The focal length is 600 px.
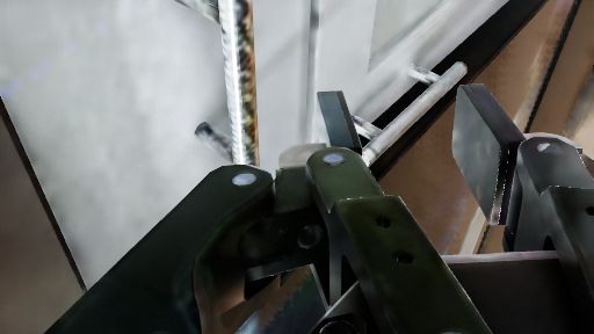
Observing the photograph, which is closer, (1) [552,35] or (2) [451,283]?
(2) [451,283]

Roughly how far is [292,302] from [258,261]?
11.77 inches

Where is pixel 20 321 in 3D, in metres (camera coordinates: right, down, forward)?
(-0.109, 0.061, 0.238)

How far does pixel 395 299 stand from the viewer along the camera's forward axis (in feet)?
0.266

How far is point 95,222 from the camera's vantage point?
0.851ft

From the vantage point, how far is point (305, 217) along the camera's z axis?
0.393 ft

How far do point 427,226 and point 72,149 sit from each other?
0.484 meters

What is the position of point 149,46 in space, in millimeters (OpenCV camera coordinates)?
(-57, -46, 232)

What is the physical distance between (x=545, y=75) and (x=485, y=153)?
73.5 centimetres

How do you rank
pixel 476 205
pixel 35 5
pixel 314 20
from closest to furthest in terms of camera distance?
pixel 35 5, pixel 314 20, pixel 476 205

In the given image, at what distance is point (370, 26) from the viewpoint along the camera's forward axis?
0.369 metres

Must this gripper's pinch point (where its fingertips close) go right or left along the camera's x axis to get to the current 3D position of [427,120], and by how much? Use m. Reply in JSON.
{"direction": "right", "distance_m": 0.075}

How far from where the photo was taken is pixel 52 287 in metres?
0.243

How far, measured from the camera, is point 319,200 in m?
0.114

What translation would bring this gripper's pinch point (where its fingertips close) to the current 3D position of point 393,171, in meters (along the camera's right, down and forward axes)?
(0.045, 0.017, 0.287)

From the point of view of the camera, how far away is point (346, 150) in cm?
12.7

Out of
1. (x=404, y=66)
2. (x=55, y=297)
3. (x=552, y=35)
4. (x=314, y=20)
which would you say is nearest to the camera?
(x=55, y=297)

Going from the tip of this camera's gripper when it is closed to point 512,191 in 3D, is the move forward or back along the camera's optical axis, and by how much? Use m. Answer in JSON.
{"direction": "back", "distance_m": 0.038}

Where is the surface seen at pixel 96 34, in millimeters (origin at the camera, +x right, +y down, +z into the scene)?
(-69, -46, 209)

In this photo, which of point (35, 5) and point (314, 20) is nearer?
point (35, 5)

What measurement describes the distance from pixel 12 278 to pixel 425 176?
0.389 meters

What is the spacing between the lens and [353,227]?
96mm

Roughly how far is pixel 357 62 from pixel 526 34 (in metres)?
0.294

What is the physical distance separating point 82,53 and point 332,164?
0.411 feet

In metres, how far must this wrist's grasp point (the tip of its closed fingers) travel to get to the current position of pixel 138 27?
0.109

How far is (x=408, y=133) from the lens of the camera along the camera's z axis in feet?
1.537

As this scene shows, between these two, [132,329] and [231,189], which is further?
[231,189]
